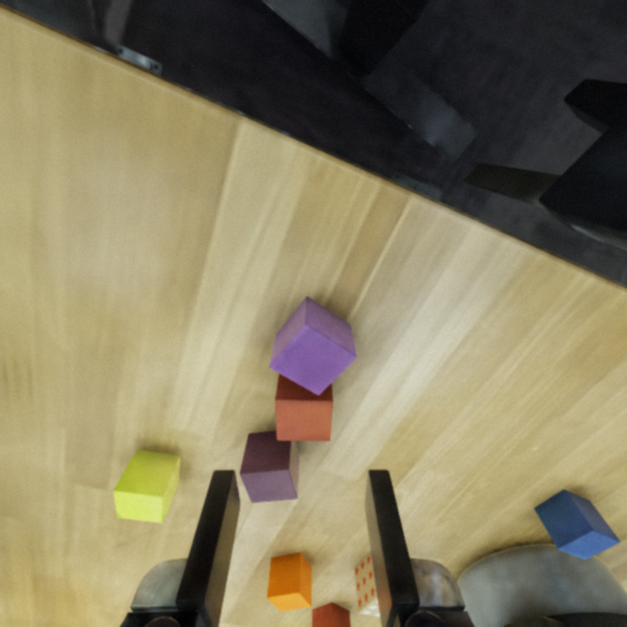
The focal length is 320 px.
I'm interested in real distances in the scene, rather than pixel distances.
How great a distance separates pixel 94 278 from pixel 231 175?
7.6cm

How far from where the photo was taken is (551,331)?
147 millimetres

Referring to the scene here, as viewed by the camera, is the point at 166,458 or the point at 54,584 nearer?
the point at 166,458

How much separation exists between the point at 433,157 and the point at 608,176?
0.724 metres

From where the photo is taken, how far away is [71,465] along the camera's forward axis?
19.7cm

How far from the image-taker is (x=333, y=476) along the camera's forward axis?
7.89 inches

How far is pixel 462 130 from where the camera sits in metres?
0.688

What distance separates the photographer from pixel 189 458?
0.631 feet

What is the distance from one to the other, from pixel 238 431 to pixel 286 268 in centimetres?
10.4

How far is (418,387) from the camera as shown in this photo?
0.164m

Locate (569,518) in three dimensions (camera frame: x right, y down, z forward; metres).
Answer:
(0.158, 0.127, 0.196)

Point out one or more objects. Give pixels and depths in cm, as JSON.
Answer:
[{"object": "blue cube", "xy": [575, 532], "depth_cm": 19.0}, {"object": "dark purple cube", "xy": [264, 481], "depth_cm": 16.2}, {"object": "yellow cube", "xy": [152, 485], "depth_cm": 17.3}, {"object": "orange cube", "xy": [292, 568], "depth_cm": 23.8}]

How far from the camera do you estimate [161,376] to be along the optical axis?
161 millimetres

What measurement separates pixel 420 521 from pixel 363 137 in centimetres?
77.8

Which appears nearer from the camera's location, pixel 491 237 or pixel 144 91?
pixel 144 91

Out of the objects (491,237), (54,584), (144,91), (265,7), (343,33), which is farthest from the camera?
(265,7)

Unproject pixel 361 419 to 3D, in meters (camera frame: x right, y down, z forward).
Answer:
(0.027, 0.059, 0.176)

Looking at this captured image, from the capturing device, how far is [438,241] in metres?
0.127
